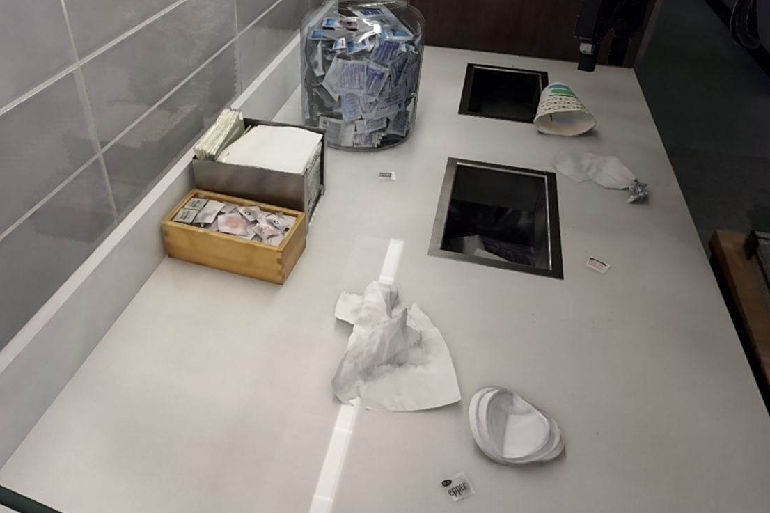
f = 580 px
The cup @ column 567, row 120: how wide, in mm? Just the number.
97
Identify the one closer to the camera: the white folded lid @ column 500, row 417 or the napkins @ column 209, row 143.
white folded lid
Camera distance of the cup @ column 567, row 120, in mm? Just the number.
1160
